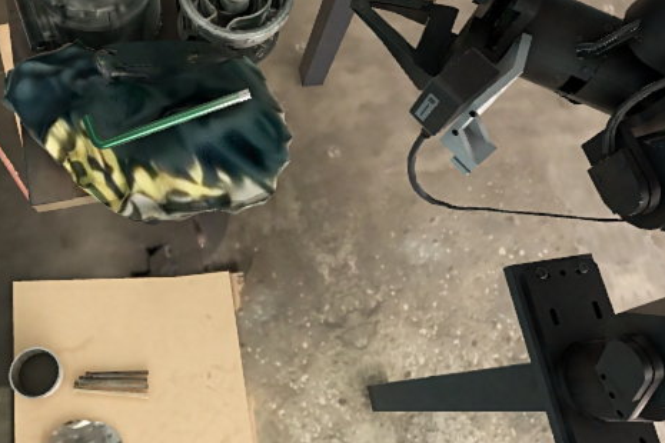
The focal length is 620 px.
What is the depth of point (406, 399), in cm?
87.6
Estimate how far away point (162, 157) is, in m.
0.51
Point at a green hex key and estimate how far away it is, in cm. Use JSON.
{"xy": [175, 120], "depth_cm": 49.5}
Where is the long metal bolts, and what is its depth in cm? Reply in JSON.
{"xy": [93, 379], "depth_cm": 100.2}
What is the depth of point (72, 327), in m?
1.03
